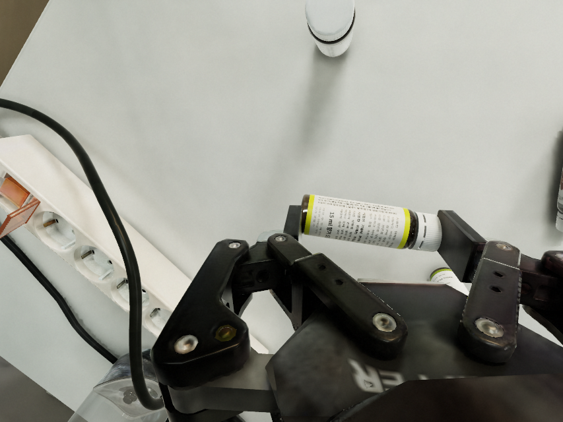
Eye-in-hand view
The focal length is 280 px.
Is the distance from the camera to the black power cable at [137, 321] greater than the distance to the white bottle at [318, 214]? Yes
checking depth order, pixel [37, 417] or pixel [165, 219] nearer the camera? Pixel [165, 219]
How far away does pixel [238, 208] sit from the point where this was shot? 25.8 centimetres
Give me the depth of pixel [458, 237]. 12.9 centimetres
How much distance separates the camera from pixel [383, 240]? 15.0 centimetres
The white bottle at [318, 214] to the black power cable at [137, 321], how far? 13.9 centimetres
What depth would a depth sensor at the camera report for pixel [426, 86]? 19.0 centimetres
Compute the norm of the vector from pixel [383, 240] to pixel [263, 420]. 35.7 centimetres
